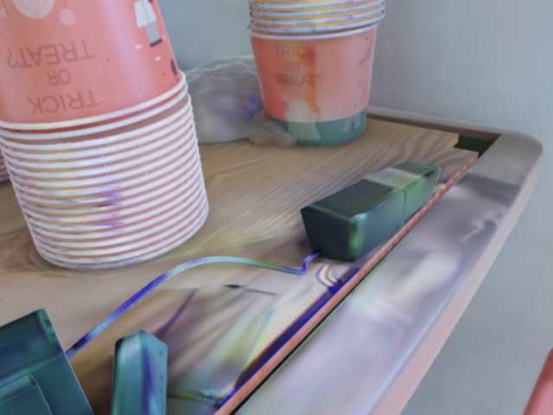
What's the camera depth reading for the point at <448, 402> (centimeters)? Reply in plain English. 101.9 cm from the camera.
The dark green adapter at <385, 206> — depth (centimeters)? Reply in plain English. Roughly 42.1 cm from the viewpoint.
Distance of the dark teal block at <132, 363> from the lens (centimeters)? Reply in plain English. Estimated at 30.4 cm.
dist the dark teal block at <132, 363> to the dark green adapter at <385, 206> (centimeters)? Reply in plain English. Approximately 22.9 cm.
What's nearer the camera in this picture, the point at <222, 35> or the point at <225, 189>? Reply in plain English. It's the point at <225, 189>.
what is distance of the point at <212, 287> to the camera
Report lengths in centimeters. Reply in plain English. I'd estimate 40.6 cm.
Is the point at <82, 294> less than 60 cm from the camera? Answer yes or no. yes
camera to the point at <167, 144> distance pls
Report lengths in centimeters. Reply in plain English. The camera is 43.0 cm from the point at <167, 144>.
